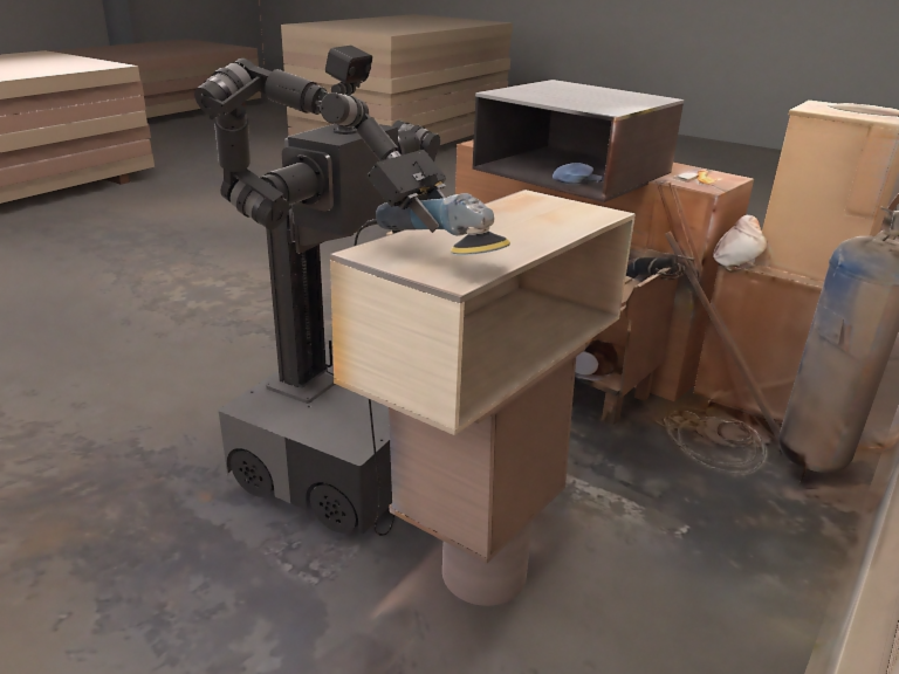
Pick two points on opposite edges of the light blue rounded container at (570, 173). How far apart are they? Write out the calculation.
Physical span ≈ 14.3 cm
Edge pixels: (553, 173), (591, 173)
Span in the image = 591 − 553 = 38 px
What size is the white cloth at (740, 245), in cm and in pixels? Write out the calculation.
Physical span ≈ 19.6 cm
Edge pixels: (722, 264), (759, 227)
Span in the image = √((759 − 722)² + (264 − 227)²) = 52 px
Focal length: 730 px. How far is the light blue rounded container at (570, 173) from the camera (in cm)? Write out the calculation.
Depth = focal length × physical span / span in the image = 730 × 14.3 / 38 = 274.7 cm
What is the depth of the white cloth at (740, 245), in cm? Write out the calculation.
Depth = focal length × physical span / span in the image = 730 × 19.6 / 52 = 275.2 cm
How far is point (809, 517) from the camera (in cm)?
253.3
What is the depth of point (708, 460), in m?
2.790
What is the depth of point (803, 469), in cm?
277.2
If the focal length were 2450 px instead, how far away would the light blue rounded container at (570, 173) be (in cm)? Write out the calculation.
Depth = focal length × physical span / span in the image = 2450 × 14.3 / 38 = 922.0 cm
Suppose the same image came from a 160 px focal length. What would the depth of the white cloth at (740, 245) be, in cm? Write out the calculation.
Depth = focal length × physical span / span in the image = 160 × 19.6 / 52 = 60.3 cm
